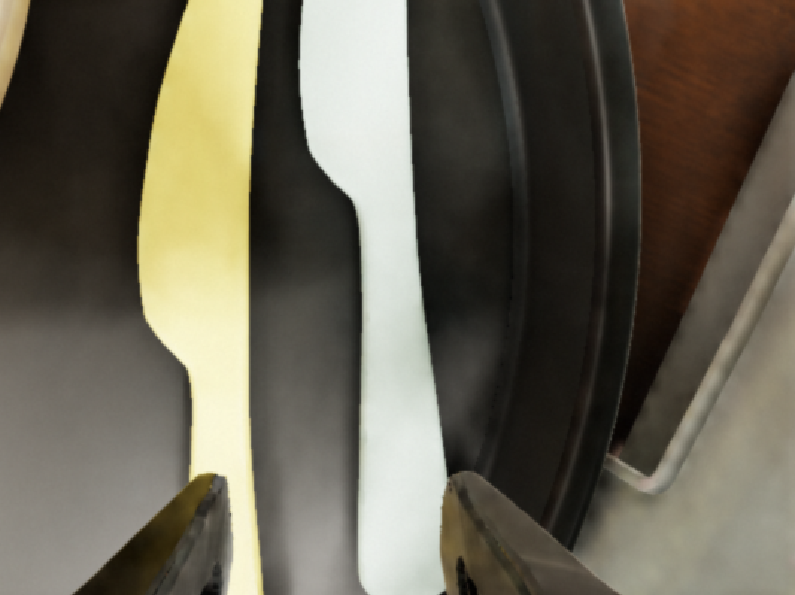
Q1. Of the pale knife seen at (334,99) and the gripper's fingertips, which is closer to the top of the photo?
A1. the pale knife seen at (334,99)

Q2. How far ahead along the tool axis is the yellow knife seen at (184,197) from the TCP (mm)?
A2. ~43 mm

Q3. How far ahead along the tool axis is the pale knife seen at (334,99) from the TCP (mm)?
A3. ~53 mm

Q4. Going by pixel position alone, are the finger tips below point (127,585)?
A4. no

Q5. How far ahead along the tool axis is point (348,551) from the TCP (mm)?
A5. ~32 mm

